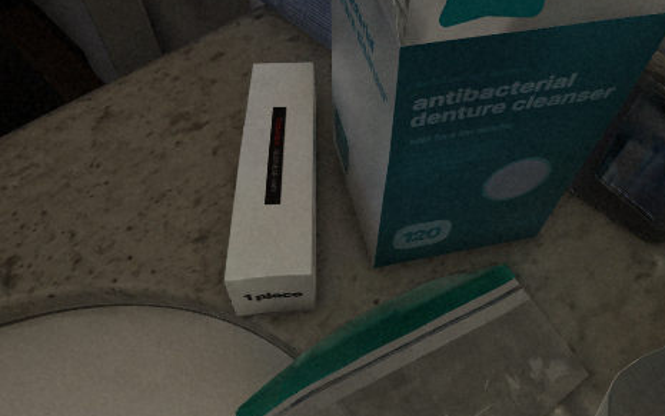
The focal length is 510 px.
The small white box seen at [269, 243] and the clear zip bag seen at [419, 379] are 0.098 metres apart.
Going straight from the spot at pixel [519, 190] to the spot at pixel [32, 197] covers 0.289 metres.
The camera's distance to the small white box seen at [269, 243] comes out to 0.251 metres.
The distance between the lens and the clear zip bag seen at [419, 379] is 0.245 metres.
The estimated depth of the spot at pixel [32, 197] from the camera is 0.323 metres.
The estimated depth of the spot at pixel [519, 190] from the camera is 0.247 metres.
Checking the spot at pixel [495, 152] against the spot at pixel [605, 300], the one with less depth is the spot at pixel [495, 152].
Along the camera's viewing axis, the spot at pixel [575, 63] is 0.179 metres out.
